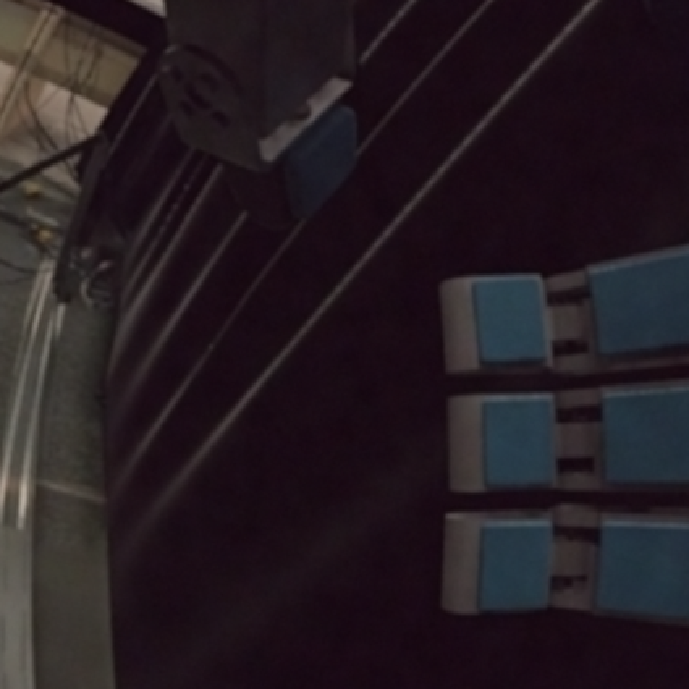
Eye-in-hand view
Need depth of the spot at pixel (612, 102) from the camera. In cm, please. Answer: Around 39.3 cm
The spot at pixel (275, 34) is how far from the camera (cm)? Answer: Around 7.0 cm
What depth does the camera see the spot at pixel (607, 398) at (cm)? Answer: Around 12.2 cm
Which is at less depth: the spot at pixel (587, 675) or the spot at pixel (340, 4)? Answer: The spot at pixel (340, 4)
What's the length of the vector from the spot at pixel (340, 4) to the spot at pixel (275, 34) (cm)? Answer: Around 1.9 cm
How far back from the lens is the spot at pixel (198, 536) (cm)? Answer: Around 63.1 cm
From the camera, how far is the spot at pixel (257, 406) (cm)? Answer: Around 59.1 cm
